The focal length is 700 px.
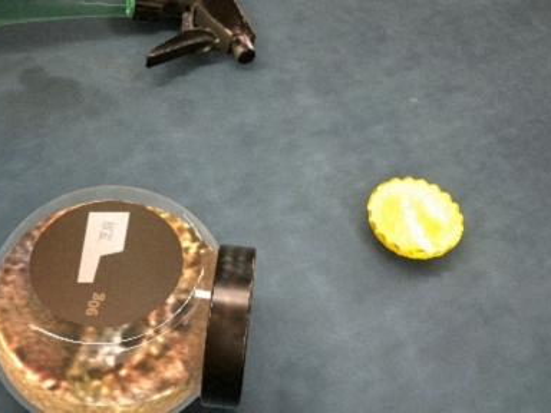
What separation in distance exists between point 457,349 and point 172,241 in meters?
0.151

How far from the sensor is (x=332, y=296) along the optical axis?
0.339 m

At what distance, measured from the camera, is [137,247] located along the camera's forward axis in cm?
25.9

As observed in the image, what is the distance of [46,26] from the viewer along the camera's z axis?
431 millimetres

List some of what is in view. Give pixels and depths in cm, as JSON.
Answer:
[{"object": "yellow scalloped disc", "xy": [419, 234], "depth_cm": 36.6}]

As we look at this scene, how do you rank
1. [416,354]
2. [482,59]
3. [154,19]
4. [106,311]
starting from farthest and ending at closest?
[482,59]
[154,19]
[416,354]
[106,311]

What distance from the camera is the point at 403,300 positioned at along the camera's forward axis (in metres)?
0.342

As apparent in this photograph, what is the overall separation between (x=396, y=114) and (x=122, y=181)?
0.170m

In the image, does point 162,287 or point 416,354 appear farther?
point 416,354

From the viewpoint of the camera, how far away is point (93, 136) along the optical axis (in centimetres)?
38.1

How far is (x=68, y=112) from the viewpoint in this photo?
1.279 feet

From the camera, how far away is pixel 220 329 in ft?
0.832

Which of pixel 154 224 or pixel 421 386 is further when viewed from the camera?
pixel 421 386

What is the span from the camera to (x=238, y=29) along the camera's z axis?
427mm

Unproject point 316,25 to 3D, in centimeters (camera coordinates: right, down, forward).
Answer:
(2.7, -12.1, 46.7)

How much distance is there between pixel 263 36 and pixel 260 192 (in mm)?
130

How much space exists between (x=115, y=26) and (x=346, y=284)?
0.225 metres

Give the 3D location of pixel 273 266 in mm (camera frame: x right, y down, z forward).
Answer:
(-1, 29, 345)
